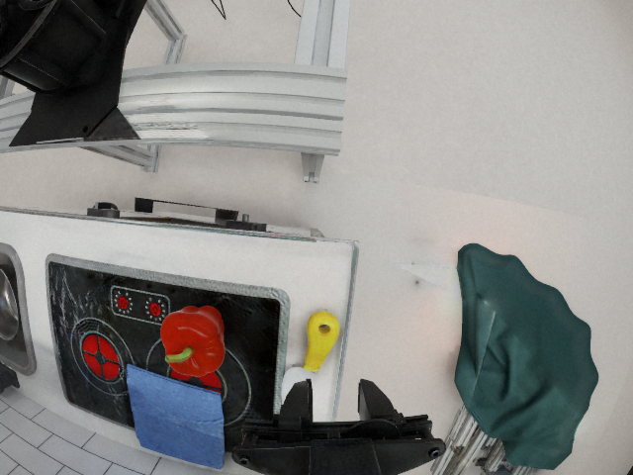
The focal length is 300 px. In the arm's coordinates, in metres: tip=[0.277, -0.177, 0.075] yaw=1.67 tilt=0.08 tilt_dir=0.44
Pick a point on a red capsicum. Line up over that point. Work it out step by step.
Red capsicum: pixel (197, 350)
Where the gripper would land: (327, 354)
Error right in the image ~ -0.093 m
Error up in the image ~ 0.023 m
Image right, in the arm's axes = (cos(yaw), sin(yaw)) = (cos(1.67), sin(1.67)) = (-0.099, 0.995)
Image up, in the arm's axes = (-sin(yaw), cos(yaw)) = (-0.995, -0.099)
Move = error right * image right + error up * image up = -0.093 * (-0.099, 0.995) + 0.023 * (-0.995, -0.099) = (-0.014, -0.095) m
New position = tip + move = (0.277, -0.177) + (-0.014, -0.095) = (0.263, -0.272) m
Distance to move = sqrt((-0.014)**2 + (-0.095)**2) = 0.096 m
Lined up already (within 0.02 m)? 0.096 >= 0.02, so no
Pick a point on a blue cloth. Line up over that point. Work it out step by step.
Blue cloth: pixel (200, 441)
Where the gripper would land: (327, 354)
Error right in the image ~ -0.129 m
Error up in the image ~ -0.110 m
Image right, in the arm's axes = (cos(yaw), sin(yaw)) = (cos(1.67), sin(1.67)) = (-0.099, 0.995)
Image up, in the arm's axes = (-sin(yaw), cos(yaw)) = (-0.995, -0.099)
Move = error right * image right + error up * image up = -0.129 * (-0.099, 0.995) + (-0.110) * (-0.995, -0.099) = (0.122, -0.117) m
New position = tip + move = (0.277, -0.177) + (0.122, -0.117) = (0.399, -0.294) m
Distance to move = sqrt(0.122**2 + (-0.117)**2) = 0.169 m
Lined up already (within 0.02 m)? 0.169 >= 0.02, so no
